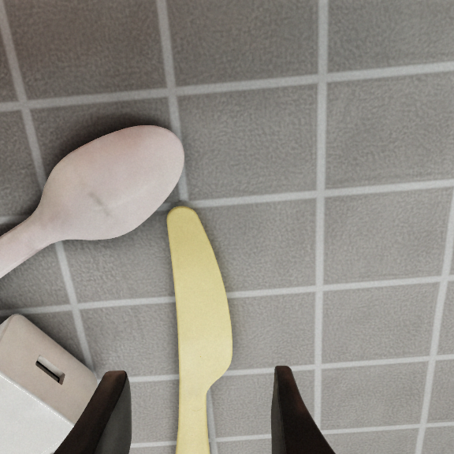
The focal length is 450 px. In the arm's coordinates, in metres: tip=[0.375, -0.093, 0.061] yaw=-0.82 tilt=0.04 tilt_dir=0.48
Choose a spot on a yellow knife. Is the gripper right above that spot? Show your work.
Yellow knife: pixel (195, 284)
Going straight down, the gripper lands at: (202, 317)
Error right in the picture ≈ -0.002 m
Error up in the picture ≈ 0.014 m
Picture right, in the arm's axes = (cos(yaw), sin(yaw)) = (cos(-0.82), sin(-0.82)) = (0.682, -0.731)
Picture up, in the arm's axes = (-sin(yaw), cos(yaw)) = (0.731, 0.682)
Move = error right · picture right + error up · picture up = -0.002 · (0.682, -0.731) + 0.014 · (0.731, 0.682) = (0.009, 0.011) m
Goal = tip + move = (0.375, -0.093) + (0.009, 0.011) = (0.384, -0.082) m
Length of the move = √(0.009² + 0.011²) = 0.014 m
Lined up (within 0.02 m)? 0.014 < 0.02, so yes
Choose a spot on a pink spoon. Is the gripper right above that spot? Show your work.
Pink spoon: pixel (121, 193)
Going straight down, the gripper lands at: (202, 317)
Error right in the picture ≈ -0.025 m
Error up in the picture ≈ 0.054 m
Picture right, in the arm's axes = (cos(yaw), sin(yaw)) = (cos(-0.82), sin(-0.82)) = (0.682, -0.731)
Picture up, in the arm's axes = (-sin(yaw), cos(yaw)) = (0.731, 0.682)
Move = error right · picture right + error up · picture up = -0.025 · (0.682, -0.731) + 0.054 · (0.731, 0.682) = (0.022, 0.055) m
Goal = tip + move = (0.375, -0.093) + (0.022, 0.055) = (0.397, -0.038) m
Length of the move = √(0.022² + 0.055²) = 0.059 m
Lined up (within 0.02 m)? 0.059 ≥ 0.02, so no
